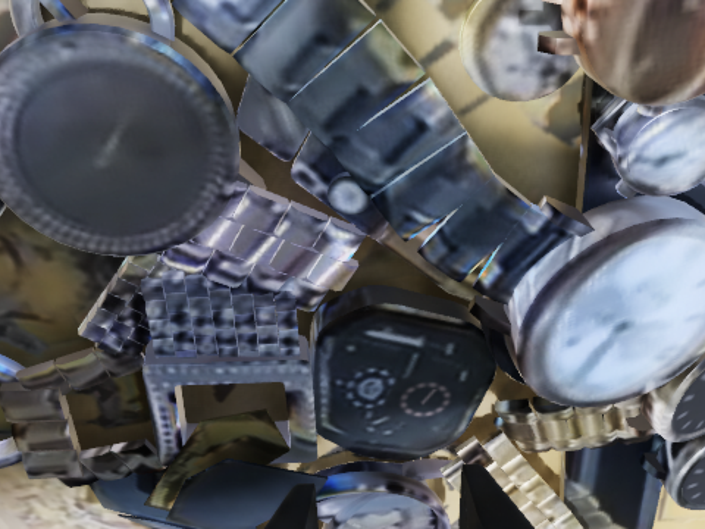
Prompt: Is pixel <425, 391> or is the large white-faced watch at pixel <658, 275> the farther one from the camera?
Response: pixel <425, 391>

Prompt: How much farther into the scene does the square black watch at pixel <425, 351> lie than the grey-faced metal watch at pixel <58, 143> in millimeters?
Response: ~39 mm

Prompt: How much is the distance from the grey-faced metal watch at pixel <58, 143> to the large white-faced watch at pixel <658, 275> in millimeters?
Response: ~108 mm

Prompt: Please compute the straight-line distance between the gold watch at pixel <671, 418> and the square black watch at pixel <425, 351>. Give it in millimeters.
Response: ~58 mm

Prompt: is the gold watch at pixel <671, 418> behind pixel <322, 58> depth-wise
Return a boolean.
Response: true

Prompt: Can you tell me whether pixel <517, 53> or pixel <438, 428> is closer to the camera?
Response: pixel <517, 53>

